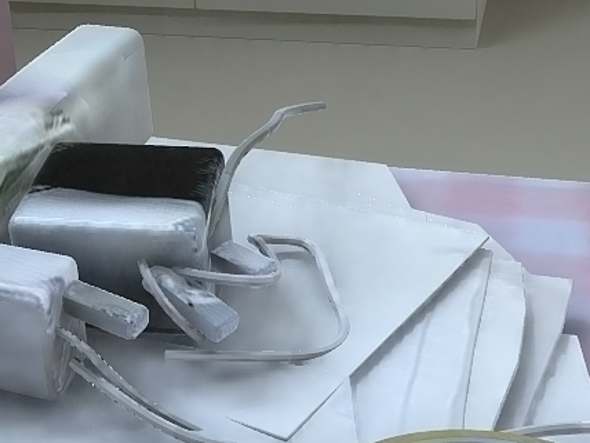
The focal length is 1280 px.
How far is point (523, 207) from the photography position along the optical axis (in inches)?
19.76

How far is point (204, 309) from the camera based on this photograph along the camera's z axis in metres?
0.37

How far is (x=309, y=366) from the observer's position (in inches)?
15.14

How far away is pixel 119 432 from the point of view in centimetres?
35.6

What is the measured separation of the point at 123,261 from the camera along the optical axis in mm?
379

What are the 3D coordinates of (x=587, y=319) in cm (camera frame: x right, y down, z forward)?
(9.5, 3.1, 43.5)

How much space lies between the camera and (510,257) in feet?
1.49

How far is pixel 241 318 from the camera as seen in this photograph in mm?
411

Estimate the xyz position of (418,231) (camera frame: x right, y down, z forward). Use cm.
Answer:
(4.2, 0.3, 45.2)

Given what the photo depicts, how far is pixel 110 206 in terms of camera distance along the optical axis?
38.5 centimetres

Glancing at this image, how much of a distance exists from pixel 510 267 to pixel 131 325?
144 millimetres
